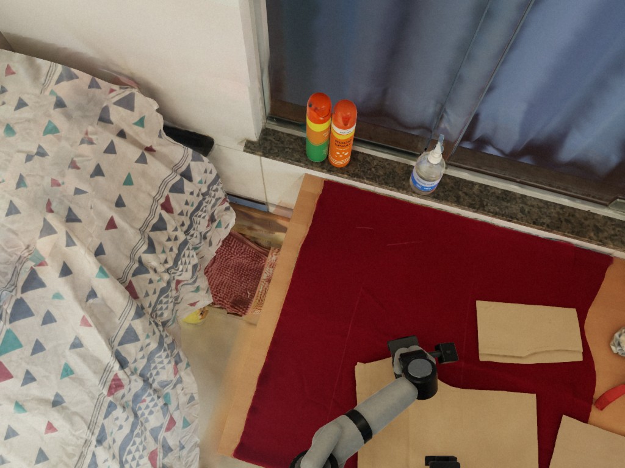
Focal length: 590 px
The image puts the orange spray can at (x=343, y=148) at a depth of 1.39 meters.
The estimated distance from the red strip at (x=613, y=397) to the orange spray can at (x=343, y=148) is 0.88 meters.
As far as I can tell, the red strip at (x=613, y=397) is 1.42 meters from the camera.
Measured from the camera, pixel (x=270, y=373) is 1.42 meters away.
The z-distance from the camera to pixel (x=404, y=220) is 1.56 meters.
Going straight from the multicoloured spray can at (x=314, y=134) to the clear pump bottle at (x=426, y=170) covers 0.27 meters.
